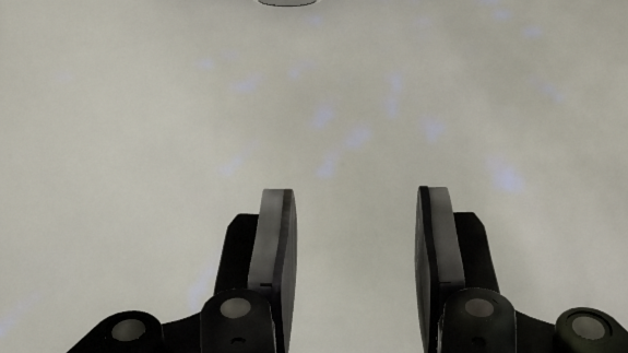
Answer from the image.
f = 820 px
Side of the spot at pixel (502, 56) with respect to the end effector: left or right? Right.
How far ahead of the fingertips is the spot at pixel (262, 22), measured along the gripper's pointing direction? 0.139 m.
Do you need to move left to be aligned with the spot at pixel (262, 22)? Yes.
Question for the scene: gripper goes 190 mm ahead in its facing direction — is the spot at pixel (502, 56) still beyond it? No.
